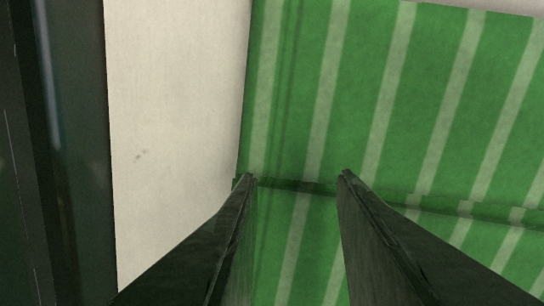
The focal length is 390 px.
The distance between the camera and the spot at (x=405, y=139) comes out to 17 cm.
The picture puts the spot at (x=280, y=297) at a depth of 21 cm.
Judging by eye, the spot at (x=331, y=211) is 19 cm from the camera.
A string stretched from the spot at (x=405, y=139) to the spot at (x=306, y=59) would measure 6 cm.
The distance from the camera to the spot at (x=509, y=9) is 16 cm.
